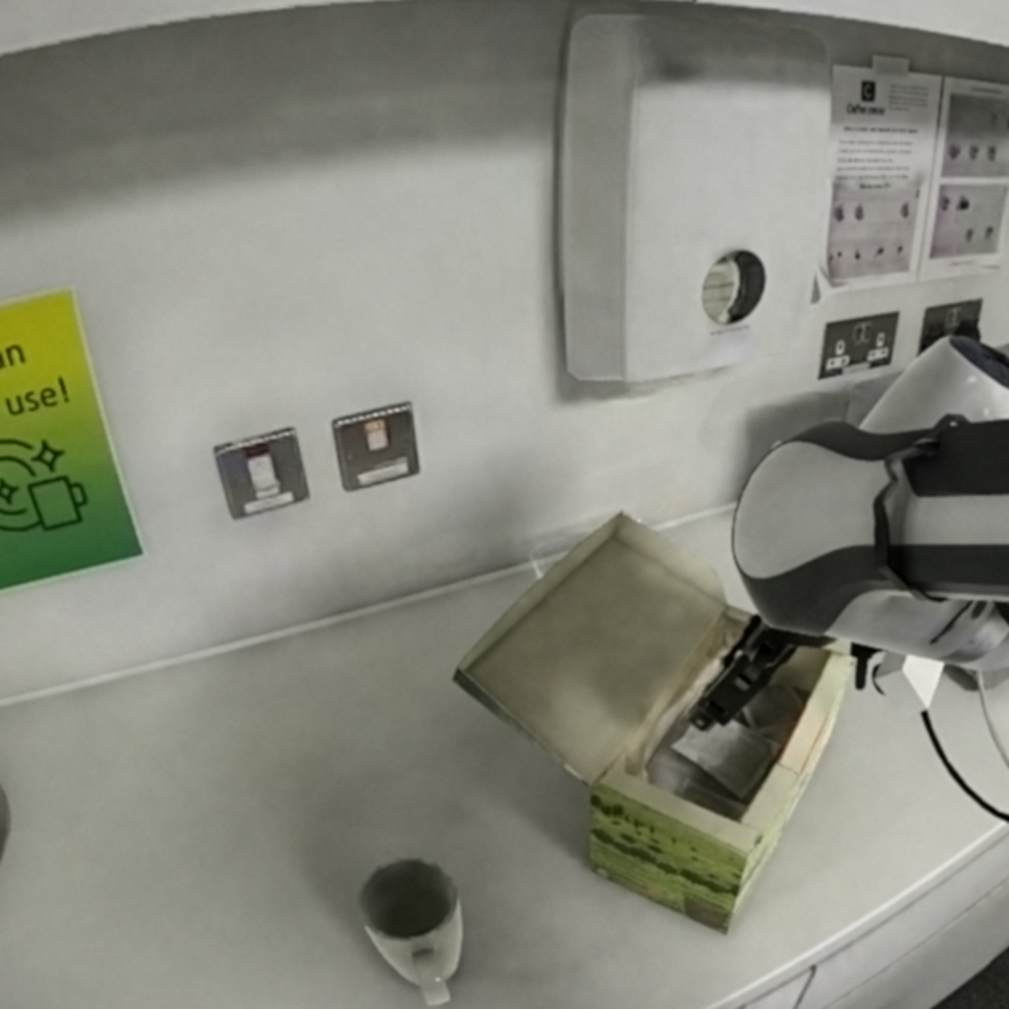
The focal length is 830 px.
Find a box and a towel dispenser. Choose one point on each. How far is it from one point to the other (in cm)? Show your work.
Box: pixel (618, 603), depth ≈ 73.2 cm
Towel dispenser: pixel (674, 111), depth ≈ 68.4 cm
Offset across the image ≈ 43.5 cm
Depth offset = 73.2 - 68.4 = 4.8 cm
Distance = √(offset across the image² + depth offset²) = √(43.5² + 4.8²) = 43.8 cm
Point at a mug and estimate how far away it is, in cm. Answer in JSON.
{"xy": [409, 902], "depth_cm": 55.5}
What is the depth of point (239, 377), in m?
0.736
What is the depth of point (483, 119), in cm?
73.7
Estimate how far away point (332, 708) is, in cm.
79.1
